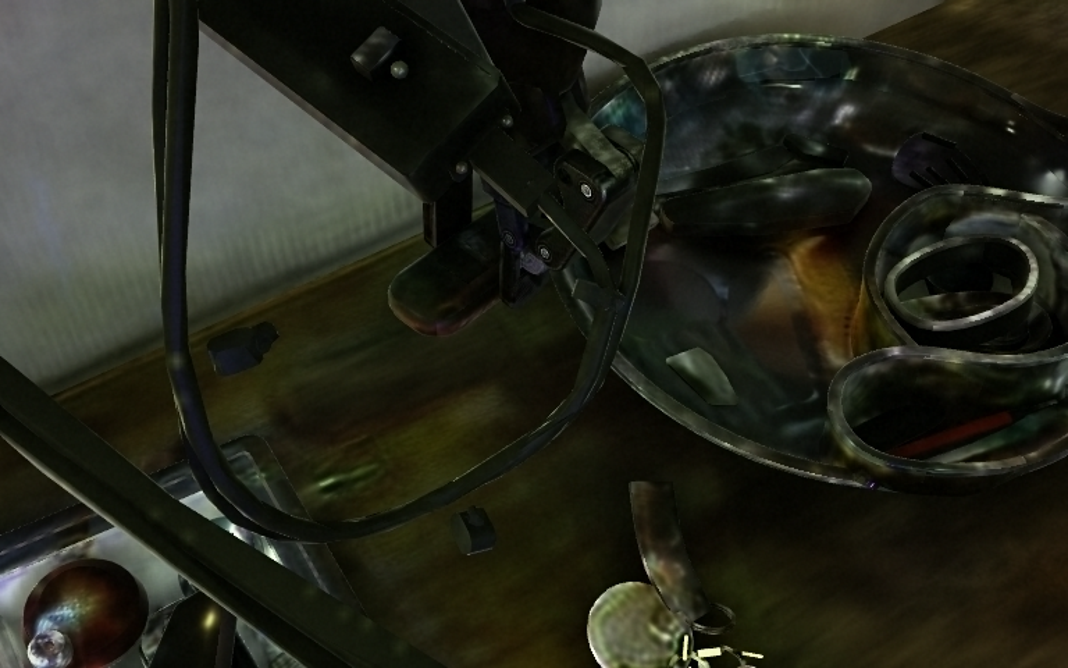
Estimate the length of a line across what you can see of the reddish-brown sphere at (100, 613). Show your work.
Real size ≈ 4.5 cm
Endpoints: (22, 613), (148, 613)
Apparent size = 148 - 22 = 126 px
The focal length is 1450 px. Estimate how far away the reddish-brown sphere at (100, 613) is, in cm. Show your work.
Depth = focal length * real size / apparent size = 1450 * 4.5 / 126 = 51.8 cm
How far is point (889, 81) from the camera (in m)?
0.74
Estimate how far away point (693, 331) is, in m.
0.65
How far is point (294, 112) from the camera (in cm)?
62.1
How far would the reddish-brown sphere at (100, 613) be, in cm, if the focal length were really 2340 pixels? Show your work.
Depth = focal length * real size / apparent size = 2340 * 4.5 / 126 = 83.6 cm
